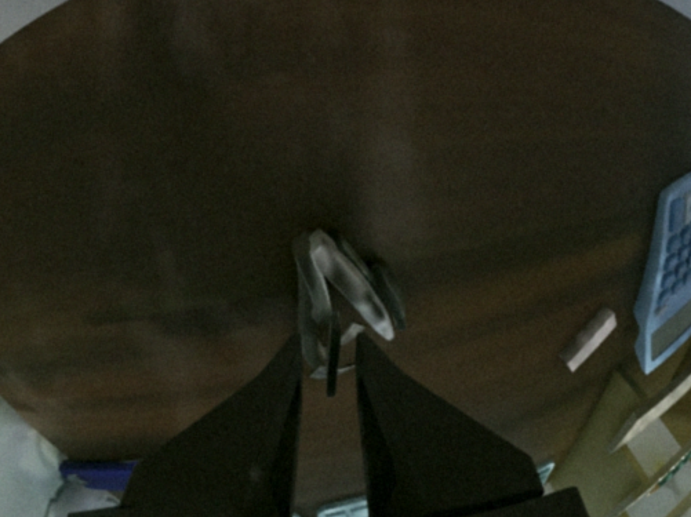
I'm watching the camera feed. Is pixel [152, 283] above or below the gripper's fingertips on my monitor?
Above
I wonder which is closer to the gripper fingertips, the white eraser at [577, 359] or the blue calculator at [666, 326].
The white eraser
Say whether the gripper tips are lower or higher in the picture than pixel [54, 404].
Higher
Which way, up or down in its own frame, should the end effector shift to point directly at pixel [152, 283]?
Up
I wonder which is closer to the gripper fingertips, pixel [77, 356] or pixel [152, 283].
Pixel [152, 283]
